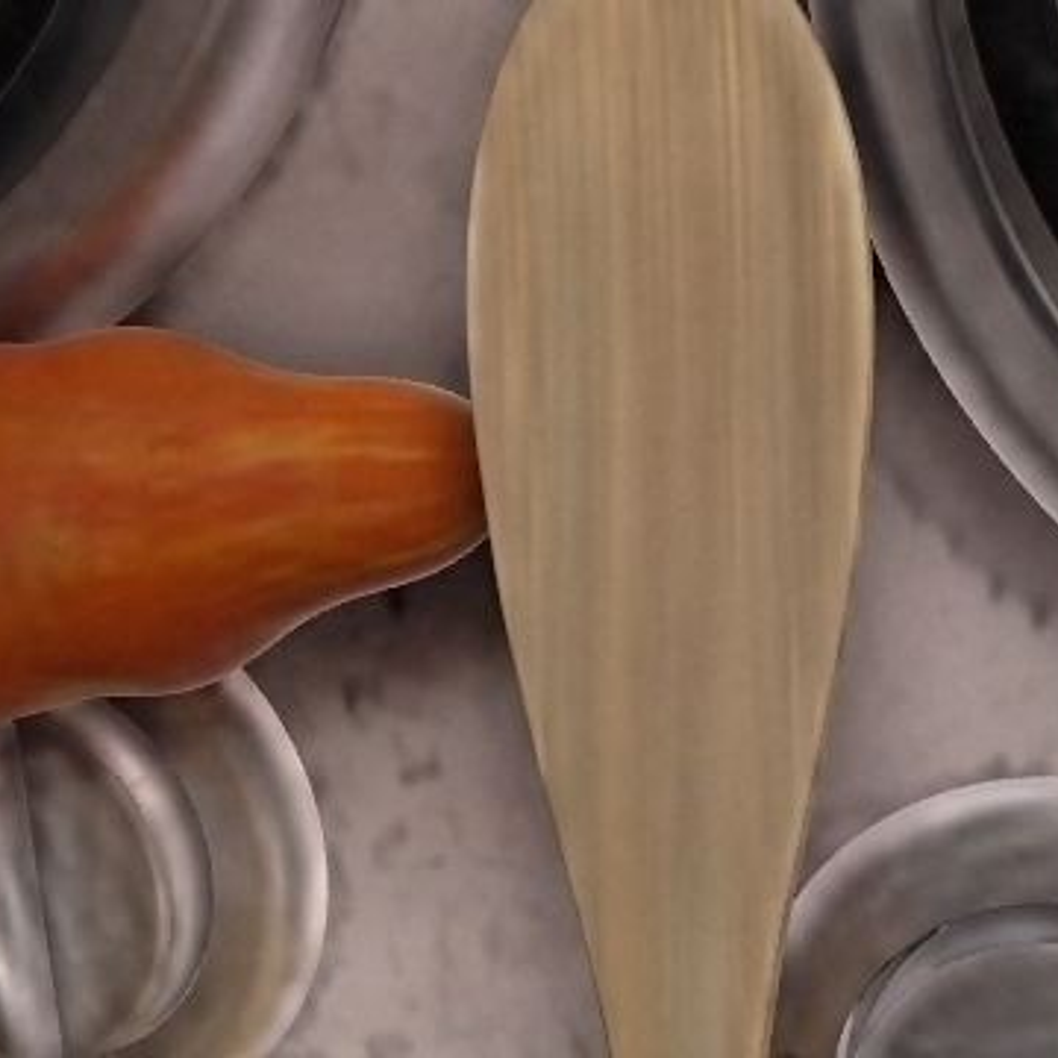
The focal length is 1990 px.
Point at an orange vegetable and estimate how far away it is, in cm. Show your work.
Pixel: (274, 498)
Edges: (98, 329), (135, 695)
Span in pixels = √((135 − 98)² + (695 − 329)²) = 368 px
True span ≈ 2.9 cm
Depth = focal length × true span ÷ span in pixels = 1990 × 2.9 ÷ 368 = 15.7 cm
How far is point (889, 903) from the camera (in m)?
0.160
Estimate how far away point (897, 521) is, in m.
0.159
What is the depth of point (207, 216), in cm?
16.9
